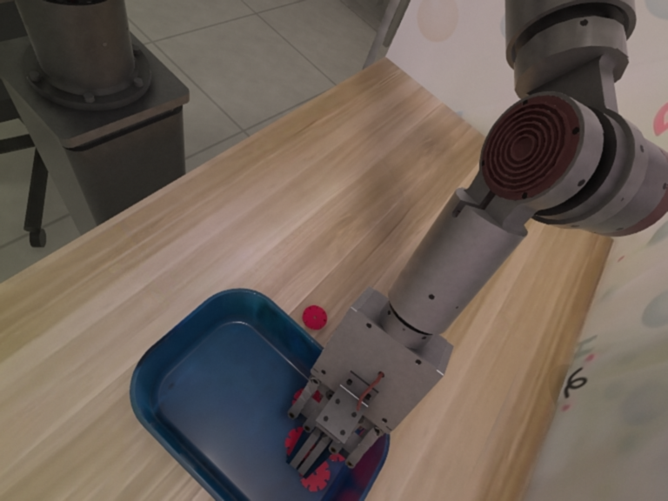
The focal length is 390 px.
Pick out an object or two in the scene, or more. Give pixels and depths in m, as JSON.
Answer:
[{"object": "red notched disc", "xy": [320, 316], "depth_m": 0.493}]

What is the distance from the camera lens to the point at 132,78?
0.48 metres

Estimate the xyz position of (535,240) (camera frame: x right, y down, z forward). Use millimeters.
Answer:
(361, -18, 691)

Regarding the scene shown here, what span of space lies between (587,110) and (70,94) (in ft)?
1.67

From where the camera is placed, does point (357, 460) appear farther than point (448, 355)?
Yes

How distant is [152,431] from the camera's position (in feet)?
1.08

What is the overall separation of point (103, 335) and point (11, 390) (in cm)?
8.7

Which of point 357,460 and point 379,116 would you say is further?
point 379,116

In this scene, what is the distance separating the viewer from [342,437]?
28.8 cm

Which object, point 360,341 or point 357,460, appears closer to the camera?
point 360,341

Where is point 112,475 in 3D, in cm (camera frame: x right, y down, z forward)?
(-20.7, 21.0, 36.1)

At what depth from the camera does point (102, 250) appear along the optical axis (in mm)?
457

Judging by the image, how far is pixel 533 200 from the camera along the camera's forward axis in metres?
0.20

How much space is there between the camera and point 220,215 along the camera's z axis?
0.53 m

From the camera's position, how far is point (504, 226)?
8.68 inches

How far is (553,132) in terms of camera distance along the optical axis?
0.20 meters

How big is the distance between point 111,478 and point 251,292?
0.698ft
